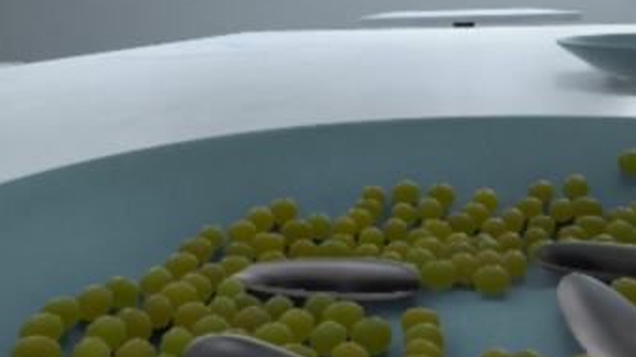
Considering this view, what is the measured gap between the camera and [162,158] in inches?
4.47

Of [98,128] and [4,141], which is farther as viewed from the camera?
[98,128]

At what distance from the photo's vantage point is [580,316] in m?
0.084

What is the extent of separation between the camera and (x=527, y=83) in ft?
1.294

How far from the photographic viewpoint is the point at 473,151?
0.445 feet

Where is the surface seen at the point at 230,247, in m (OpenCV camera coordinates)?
(-0.014, 0.010, 0.100)

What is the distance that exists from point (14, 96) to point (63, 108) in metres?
0.071

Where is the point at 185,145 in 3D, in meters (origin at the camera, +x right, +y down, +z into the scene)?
(-0.024, -0.006, 0.118)

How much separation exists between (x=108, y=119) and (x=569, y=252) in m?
0.233

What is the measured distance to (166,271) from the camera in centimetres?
8.9

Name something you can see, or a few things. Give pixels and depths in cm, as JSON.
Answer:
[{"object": "sunflower seed", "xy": [582, 297], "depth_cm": 8.8}]

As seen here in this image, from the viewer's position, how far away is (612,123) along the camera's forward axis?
0.139 meters

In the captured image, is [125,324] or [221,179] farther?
[221,179]

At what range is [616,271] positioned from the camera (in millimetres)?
100

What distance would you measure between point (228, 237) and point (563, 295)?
48mm

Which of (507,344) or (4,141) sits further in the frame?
(4,141)

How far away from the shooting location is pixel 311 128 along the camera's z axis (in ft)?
0.438

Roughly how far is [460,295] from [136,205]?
0.051m
